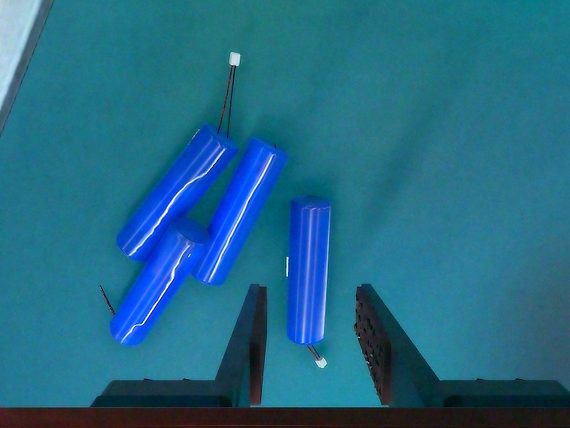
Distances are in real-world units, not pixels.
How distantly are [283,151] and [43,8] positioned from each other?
115mm

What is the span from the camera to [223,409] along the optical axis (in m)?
0.084

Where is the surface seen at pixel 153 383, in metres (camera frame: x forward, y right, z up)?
(0.098, -0.026, -0.034)

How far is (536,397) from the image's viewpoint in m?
0.093

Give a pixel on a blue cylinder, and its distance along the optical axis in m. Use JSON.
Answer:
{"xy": [300, 309], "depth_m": 0.222}

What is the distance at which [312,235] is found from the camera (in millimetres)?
212

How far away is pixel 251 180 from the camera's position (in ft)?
0.673

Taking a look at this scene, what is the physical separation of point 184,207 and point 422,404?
13.3 cm

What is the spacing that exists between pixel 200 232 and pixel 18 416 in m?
0.132

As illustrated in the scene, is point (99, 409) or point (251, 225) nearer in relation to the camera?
point (99, 409)

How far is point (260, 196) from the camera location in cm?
20.9

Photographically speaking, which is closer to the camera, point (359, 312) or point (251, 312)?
point (251, 312)

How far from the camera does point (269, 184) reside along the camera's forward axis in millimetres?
209

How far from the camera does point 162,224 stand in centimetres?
21.1

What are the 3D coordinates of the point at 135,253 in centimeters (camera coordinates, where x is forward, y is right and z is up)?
(21.5, -6.5, -1.7)

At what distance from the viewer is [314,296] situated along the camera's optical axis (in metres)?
0.220

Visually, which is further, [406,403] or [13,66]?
[13,66]

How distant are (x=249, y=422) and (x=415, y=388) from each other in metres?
0.049
